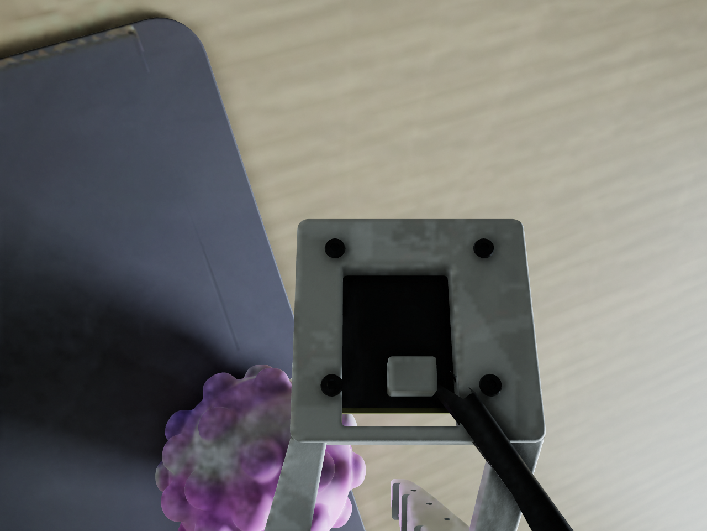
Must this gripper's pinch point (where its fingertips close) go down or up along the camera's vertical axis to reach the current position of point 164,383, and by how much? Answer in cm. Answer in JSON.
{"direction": "up", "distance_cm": 2.9}

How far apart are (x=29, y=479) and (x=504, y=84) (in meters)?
0.215

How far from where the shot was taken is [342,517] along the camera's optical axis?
0.679ft

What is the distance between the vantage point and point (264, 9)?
20.0 cm

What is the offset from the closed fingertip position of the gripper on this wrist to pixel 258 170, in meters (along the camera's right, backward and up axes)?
(-0.028, -0.010, 0.102)

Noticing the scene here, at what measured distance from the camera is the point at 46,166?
0.190 metres

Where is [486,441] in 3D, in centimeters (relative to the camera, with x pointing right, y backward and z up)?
(2.3, -11.1, -3.1)

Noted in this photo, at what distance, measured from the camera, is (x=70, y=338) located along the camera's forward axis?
206 millimetres

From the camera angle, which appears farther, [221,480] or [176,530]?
[176,530]

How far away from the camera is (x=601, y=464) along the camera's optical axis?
30.6cm

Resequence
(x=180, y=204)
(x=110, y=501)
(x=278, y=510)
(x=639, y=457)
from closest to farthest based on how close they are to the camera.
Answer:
1. (x=278, y=510)
2. (x=180, y=204)
3. (x=110, y=501)
4. (x=639, y=457)

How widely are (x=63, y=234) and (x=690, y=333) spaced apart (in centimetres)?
27.3

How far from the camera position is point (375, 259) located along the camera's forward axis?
12.7 centimetres

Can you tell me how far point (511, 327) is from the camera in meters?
0.122

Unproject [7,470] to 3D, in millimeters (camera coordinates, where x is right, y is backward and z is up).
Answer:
(-114, -211, -68)

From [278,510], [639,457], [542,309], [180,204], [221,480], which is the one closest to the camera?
[278,510]

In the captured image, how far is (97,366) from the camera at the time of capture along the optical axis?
211mm

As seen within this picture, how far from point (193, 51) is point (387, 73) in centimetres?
6.5

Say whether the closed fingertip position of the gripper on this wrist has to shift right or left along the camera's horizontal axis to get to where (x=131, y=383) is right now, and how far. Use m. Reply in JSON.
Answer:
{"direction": "left", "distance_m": 0.071}

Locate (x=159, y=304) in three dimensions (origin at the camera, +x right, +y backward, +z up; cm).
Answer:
(-6.5, -21.2, -1.3)

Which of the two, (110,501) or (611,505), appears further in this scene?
(611,505)

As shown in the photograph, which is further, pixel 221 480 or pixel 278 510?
pixel 221 480

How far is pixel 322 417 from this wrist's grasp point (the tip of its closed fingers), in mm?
97

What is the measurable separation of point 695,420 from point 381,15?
0.252 m

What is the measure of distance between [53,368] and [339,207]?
0.109 meters

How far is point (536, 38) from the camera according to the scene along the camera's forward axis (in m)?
0.233
